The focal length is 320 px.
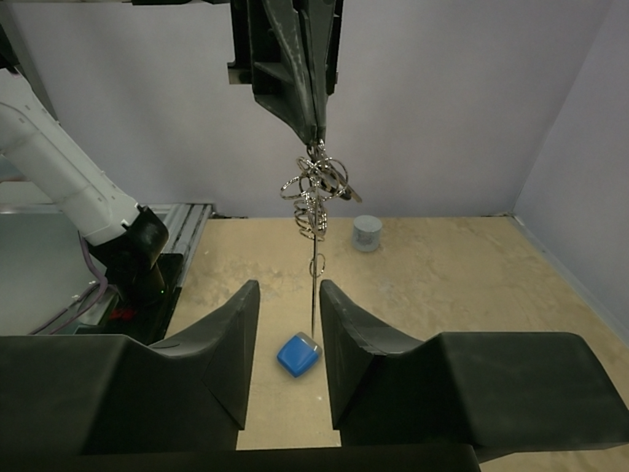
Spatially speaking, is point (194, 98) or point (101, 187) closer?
point (101, 187)

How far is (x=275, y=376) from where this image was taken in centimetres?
43.0

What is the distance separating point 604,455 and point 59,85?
998 millimetres

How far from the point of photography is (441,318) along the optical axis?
0.514 m

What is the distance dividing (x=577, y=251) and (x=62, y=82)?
1036 mm

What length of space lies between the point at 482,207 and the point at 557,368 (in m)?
0.858

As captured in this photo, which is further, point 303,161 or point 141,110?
point 141,110

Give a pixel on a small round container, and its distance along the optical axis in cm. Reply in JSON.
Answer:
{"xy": [357, 238], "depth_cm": 63.1}

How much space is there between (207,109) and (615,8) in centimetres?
74.7

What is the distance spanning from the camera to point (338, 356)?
0.334 ft

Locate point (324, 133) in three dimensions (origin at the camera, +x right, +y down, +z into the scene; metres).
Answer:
(0.005, -0.056, 0.172)

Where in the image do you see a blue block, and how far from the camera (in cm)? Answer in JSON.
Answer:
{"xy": [296, 354], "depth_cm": 43.2}

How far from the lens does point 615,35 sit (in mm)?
544

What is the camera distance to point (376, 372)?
0.222 ft

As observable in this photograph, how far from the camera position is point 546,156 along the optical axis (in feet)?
2.277

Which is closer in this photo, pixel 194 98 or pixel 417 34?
pixel 417 34

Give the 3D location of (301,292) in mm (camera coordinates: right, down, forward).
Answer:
(-23, 98, 551)

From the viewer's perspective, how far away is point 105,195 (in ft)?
1.270

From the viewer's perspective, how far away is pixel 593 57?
1.918 ft
